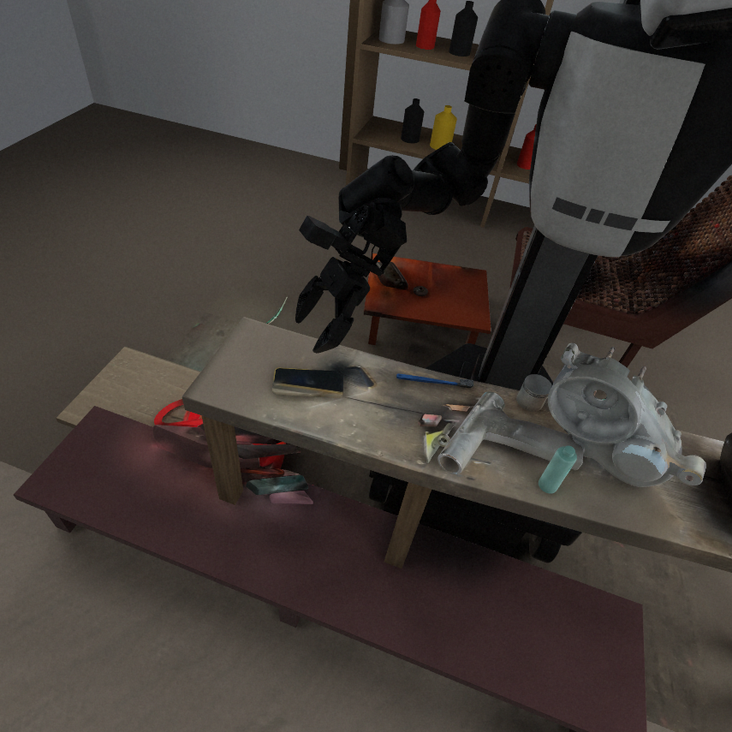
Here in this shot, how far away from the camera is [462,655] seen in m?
1.23

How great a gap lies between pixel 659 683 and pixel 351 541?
907 mm

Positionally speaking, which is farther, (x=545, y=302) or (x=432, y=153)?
(x=545, y=302)

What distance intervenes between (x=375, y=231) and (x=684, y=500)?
784 mm

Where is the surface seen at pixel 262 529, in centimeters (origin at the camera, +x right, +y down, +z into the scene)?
(-27.9, 43.8, 138.6)

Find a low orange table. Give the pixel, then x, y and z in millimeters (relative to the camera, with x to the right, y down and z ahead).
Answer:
(457, 303), at (366, -252, 2127)

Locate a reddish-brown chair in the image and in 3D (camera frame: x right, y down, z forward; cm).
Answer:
(596, 316), at (81.8, -17.6, 189.5)

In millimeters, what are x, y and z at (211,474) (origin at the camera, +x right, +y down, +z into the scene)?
(-444, 312, 1481)

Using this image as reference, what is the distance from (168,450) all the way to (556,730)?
4.138ft

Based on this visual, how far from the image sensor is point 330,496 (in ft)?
4.83

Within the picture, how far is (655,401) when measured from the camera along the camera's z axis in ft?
3.12

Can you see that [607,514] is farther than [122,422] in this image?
No

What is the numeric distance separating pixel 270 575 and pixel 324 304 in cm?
131.7

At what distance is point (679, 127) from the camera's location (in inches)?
29.64

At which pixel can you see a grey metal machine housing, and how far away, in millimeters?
(630, 445), 943 millimeters

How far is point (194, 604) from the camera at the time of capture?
1.43m

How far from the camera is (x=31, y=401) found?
5.985 feet

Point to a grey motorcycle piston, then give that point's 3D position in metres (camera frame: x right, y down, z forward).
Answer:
(531, 389), at (0.345, 0.049, 1.109)

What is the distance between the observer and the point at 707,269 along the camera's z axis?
5.664ft

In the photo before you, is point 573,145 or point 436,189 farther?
point 436,189

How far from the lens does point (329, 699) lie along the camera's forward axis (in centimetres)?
130.9
